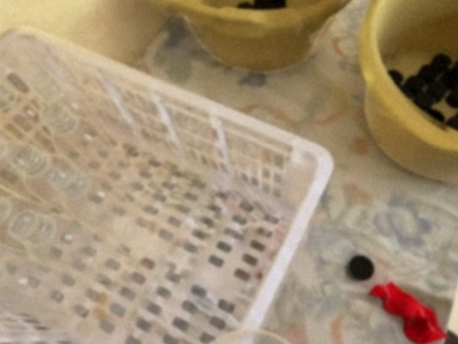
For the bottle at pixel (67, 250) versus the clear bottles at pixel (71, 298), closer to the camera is the bottle.
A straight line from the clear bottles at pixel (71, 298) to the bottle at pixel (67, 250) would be 89 millimeters long.
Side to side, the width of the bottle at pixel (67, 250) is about 54 millimeters.
